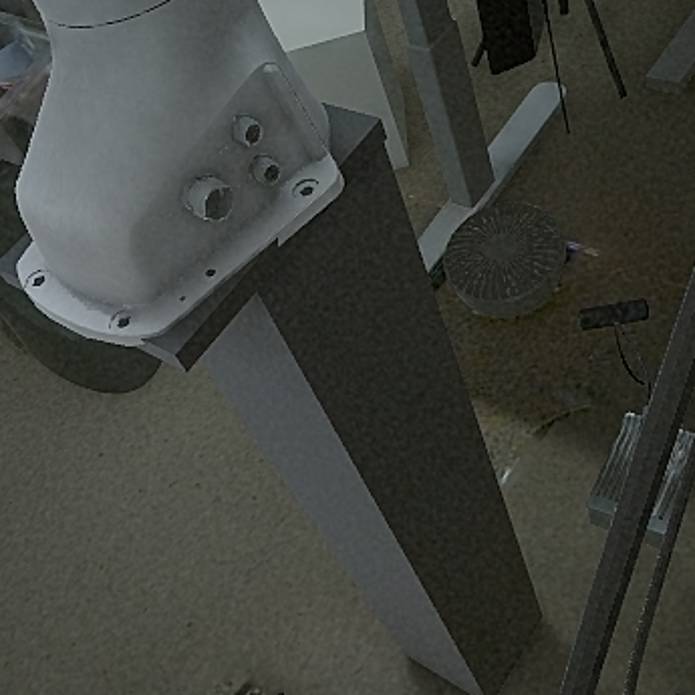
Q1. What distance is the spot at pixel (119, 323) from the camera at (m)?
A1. 0.56 m.

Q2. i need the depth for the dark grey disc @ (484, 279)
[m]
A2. 1.58 m.

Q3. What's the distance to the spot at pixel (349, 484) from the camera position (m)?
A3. 0.81 m.

